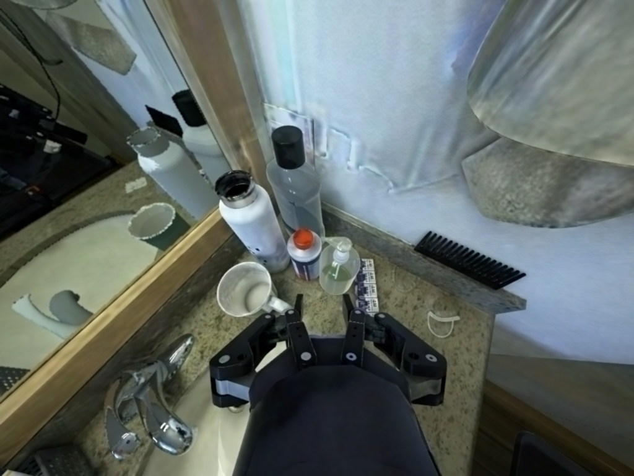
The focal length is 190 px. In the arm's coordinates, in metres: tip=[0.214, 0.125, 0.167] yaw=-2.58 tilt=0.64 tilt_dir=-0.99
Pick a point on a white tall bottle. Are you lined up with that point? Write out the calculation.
White tall bottle: pixel (257, 212)
Going straight down, the gripper lands at: (321, 320)
Offset right in the picture ≈ -0.088 m
Offset up in the picture ≈ 0.114 m
Picture right, in the arm's axes = (cos(yaw), sin(yaw)) = (cos(-2.58), sin(-2.58)) = (-0.846, -0.533)
Picture up, in the arm's axes = (-sin(yaw), cos(yaw)) = (0.533, -0.846)
Move = offset right × picture right + offset up × picture up = -0.088 × (-0.846, -0.533) + 0.114 × (0.533, -0.846) = (0.135, -0.050) m
New position = tip + move = (0.214, 0.125) + (0.135, -0.050) = (0.349, 0.075) m
Length of the move = √(0.135² + (-0.050)²) = 0.144 m
Lined up (within 0.02 m)? 0.144 ≥ 0.02, so no
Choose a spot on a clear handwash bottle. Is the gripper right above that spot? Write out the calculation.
Clear handwash bottle: pixel (332, 281)
Going straight down, the gripper lands at: (321, 320)
Offset right in the picture ≈ 0.019 m
Offset up in the picture ≈ 0.052 m
Picture right, in the arm's axes = (cos(yaw), sin(yaw)) = (cos(-2.58), sin(-2.58)) = (-0.846, -0.533)
Picture up, in the arm's axes = (-sin(yaw), cos(yaw)) = (0.533, -0.846)
Move = offset right × picture right + offset up × picture up = 0.019 × (-0.846, -0.533) + 0.052 × (0.533, -0.846) = (0.012, -0.054) m
New position = tip + move = (0.214, 0.125) + (0.012, -0.054) = (0.226, 0.071) m
Length of the move = √(0.012² + (-0.054)²) = 0.055 m
Lined up (within 0.02 m)? 0.055 ≥ 0.02, so no
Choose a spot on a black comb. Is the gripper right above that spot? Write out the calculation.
Black comb: pixel (442, 259)
Going straight down, the gripper lands at: (321, 320)
Offset right in the picture ≈ 0.230 m
Offset up in the picture ≈ 0.097 m
Picture right, in the arm's axes = (cos(yaw), sin(yaw)) = (cos(-2.58), sin(-2.58)) = (-0.846, -0.533)
Picture up, in the arm's axes = (-sin(yaw), cos(yaw)) = (0.533, -0.846)
Move = offset right × picture right + offset up × picture up = 0.230 × (-0.846, -0.533) + 0.097 × (0.533, -0.846) = (-0.143, -0.205) m
New position = tip + move = (0.214, 0.125) + (-0.143, -0.205) = (0.071, -0.080) m
Length of the move = √((-0.143)² + (-0.205)²) = 0.250 m
Lined up (within 0.02 m)? 0.250 ≥ 0.02, so no
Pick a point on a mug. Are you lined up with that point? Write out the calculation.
Mug: pixel (249, 297)
Going straight down, the gripper lands at: (321, 320)
Offset right in the picture ≈ -0.157 m
Offset up in the picture ≈ 0.046 m
Picture right, in the arm's axes = (cos(yaw), sin(yaw)) = (cos(-2.58), sin(-2.58)) = (-0.846, -0.533)
Picture up, in the arm's axes = (-sin(yaw), cos(yaw)) = (0.533, -0.846)
Move = offset right × picture right + offset up × picture up = -0.157 × (-0.846, -0.533) + 0.046 × (0.533, -0.846) = (0.157, 0.045) m
New position = tip + move = (0.214, 0.125) + (0.157, 0.045) = (0.371, 0.170) m
Length of the move = √(0.157² + 0.045²) = 0.163 m
Lined up (within 0.02 m)? 0.163 ≥ 0.02, so no
